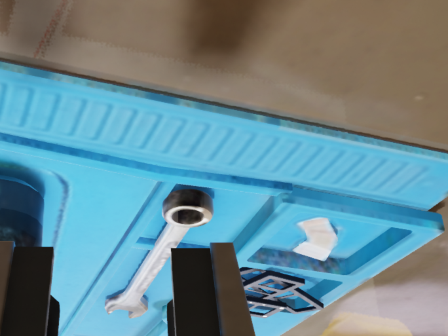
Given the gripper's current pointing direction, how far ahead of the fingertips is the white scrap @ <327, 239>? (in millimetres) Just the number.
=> 64
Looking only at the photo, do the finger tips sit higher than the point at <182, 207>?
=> no
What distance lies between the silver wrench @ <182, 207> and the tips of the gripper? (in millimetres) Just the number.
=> 64
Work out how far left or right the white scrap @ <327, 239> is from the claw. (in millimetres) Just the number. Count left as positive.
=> -68
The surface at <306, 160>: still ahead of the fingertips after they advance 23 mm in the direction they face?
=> yes
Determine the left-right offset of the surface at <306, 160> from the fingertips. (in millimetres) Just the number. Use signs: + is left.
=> -52
